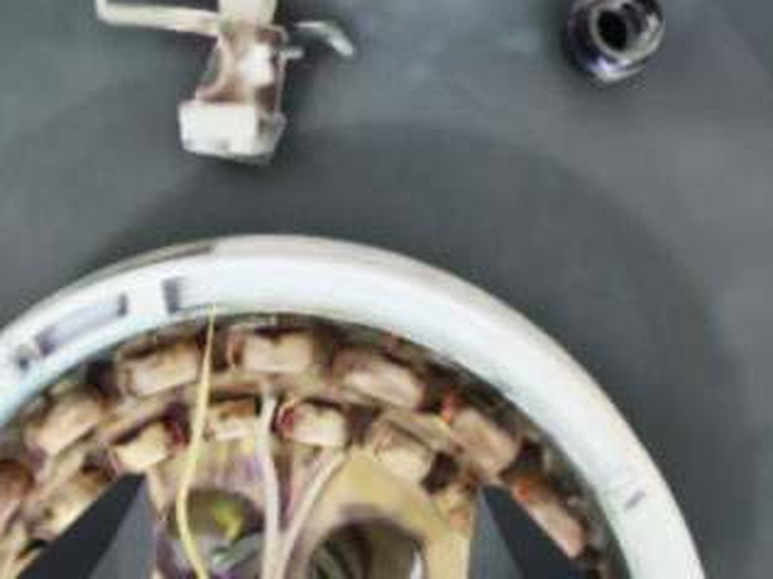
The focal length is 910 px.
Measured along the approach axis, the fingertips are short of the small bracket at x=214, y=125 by thirteen centimetres.
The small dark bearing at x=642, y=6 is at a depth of twenty-three centimetres.
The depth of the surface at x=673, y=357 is twenty-five centimetres.
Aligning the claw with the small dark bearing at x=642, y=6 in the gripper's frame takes eight centimetres right and two centimetres up.
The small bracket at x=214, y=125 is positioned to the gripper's left.
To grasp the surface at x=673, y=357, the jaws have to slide right.
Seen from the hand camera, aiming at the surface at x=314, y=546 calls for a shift down.
